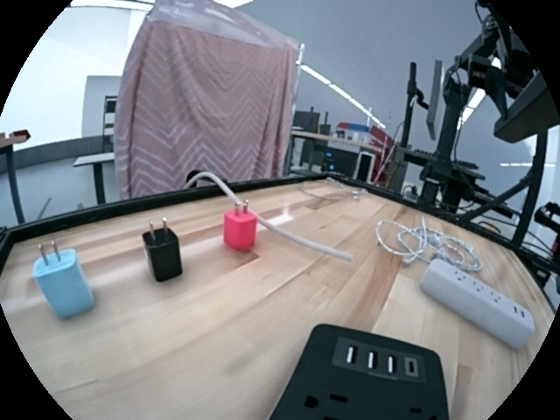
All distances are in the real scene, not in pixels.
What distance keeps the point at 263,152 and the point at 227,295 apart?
111.4 centimetres

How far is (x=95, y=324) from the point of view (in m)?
0.090

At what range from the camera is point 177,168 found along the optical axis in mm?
795

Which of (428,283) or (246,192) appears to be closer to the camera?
(428,283)

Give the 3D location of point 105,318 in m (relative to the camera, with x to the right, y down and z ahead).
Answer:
(-0.134, 0.083, 0.099)

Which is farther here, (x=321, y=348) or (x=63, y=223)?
(x=63, y=223)

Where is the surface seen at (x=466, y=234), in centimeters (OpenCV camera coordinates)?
(52.0, 6.7, 39.4)

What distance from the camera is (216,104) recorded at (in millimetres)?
856

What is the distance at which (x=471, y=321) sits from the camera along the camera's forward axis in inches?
5.00

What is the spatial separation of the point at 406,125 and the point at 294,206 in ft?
2.635

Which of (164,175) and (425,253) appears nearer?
(425,253)

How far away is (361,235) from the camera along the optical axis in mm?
310

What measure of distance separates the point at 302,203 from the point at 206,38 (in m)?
0.965

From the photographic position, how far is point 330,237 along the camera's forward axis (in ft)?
0.953

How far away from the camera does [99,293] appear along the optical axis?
117 millimetres

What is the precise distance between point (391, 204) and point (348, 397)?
1.876 feet

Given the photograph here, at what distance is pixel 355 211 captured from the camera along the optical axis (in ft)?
1.391
